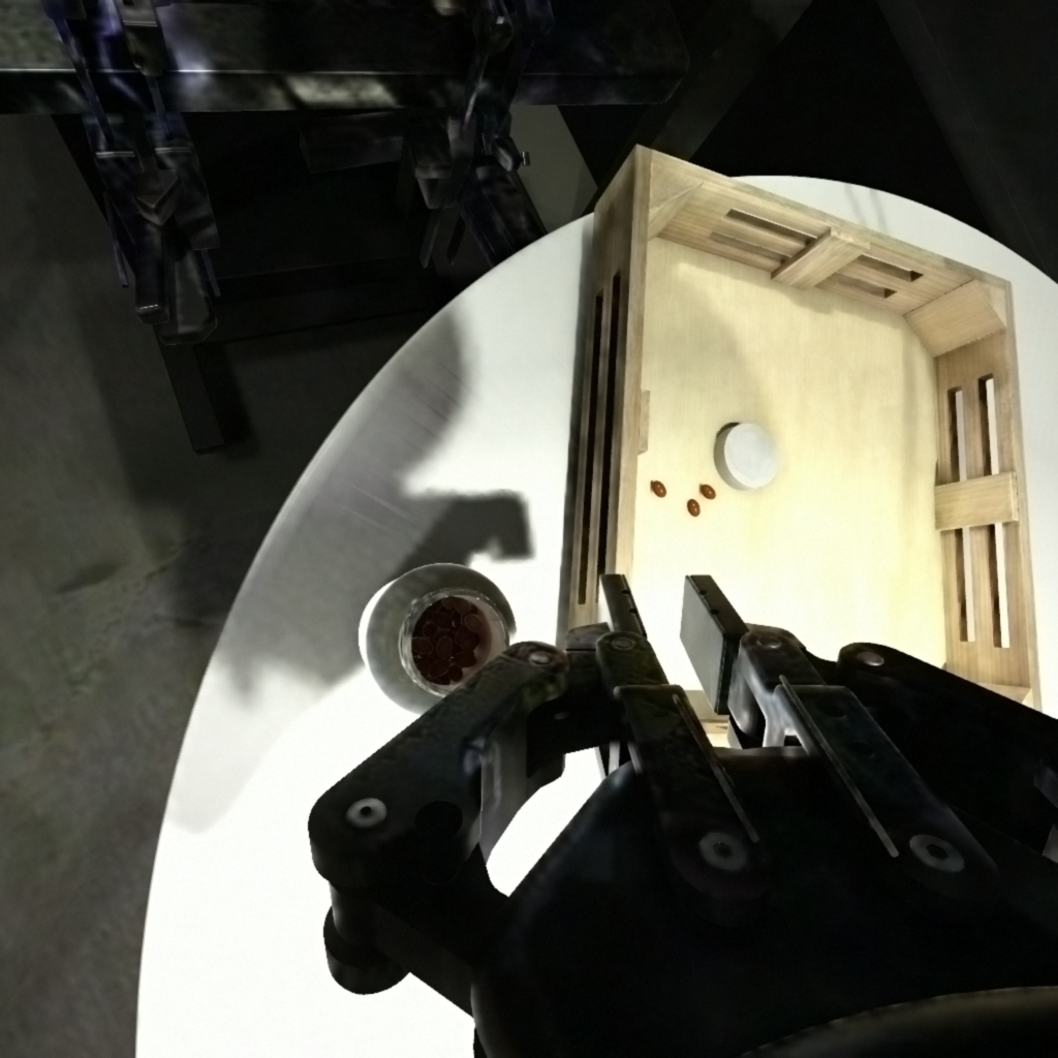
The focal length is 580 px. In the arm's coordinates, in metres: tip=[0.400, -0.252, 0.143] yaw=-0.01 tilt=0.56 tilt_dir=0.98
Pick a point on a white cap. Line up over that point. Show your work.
White cap: pixel (758, 457)
Spot straight below the gripper: (514, 609)
Gap right in the image ≈ 0.148 m
Gap up in the image ≈ 0.089 m
Image right, in the arm's axes = (cos(yaw), sin(yaw)) = (cos(-0.01), sin(-0.01)) = (1.000, -0.010)
Image up, in the arm's axes = (-sin(yaw), cos(yaw)) = (0.010, 1.000)
Move = gap right * image right + gap up * image up = 0.148 * (1.000, -0.010) + 0.089 * (0.010, 1.000) = (0.149, 0.088) m
Goal = tip + move = (0.400, -0.252) + (0.149, 0.088) = (0.549, -0.164) m
Length of the move = sqrt(0.149^2 + 0.088^2) = 0.173 m
Lined up before moving (within 0.02 m)? 0.173 >= 0.02, so no
